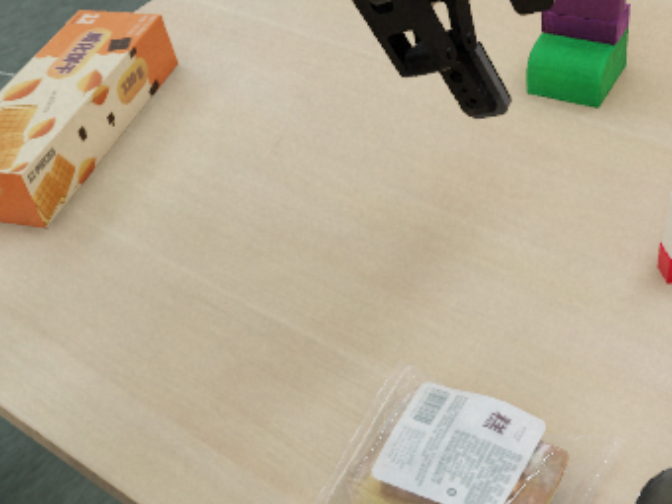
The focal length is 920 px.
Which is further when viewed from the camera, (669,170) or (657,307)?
(669,170)

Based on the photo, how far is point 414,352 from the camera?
0.573 meters

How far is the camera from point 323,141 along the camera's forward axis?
74.6 cm

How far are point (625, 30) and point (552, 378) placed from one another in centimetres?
32.5

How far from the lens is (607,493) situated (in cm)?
48.0

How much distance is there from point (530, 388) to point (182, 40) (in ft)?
1.731

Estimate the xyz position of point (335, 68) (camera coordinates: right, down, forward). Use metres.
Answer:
(0.000, -0.163, 0.819)

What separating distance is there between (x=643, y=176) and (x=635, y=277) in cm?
10.1

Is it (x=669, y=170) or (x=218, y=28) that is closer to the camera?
(x=669, y=170)

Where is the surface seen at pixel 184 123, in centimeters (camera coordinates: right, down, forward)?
(-12.8, -10.9, 79.7)

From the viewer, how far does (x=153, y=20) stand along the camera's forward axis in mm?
822

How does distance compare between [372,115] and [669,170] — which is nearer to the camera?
[669,170]

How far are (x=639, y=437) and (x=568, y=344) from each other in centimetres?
7.7

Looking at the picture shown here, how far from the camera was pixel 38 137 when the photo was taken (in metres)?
0.720

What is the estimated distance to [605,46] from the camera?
708 millimetres

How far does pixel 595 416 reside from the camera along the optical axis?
515 millimetres

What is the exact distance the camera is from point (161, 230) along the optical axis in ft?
2.300
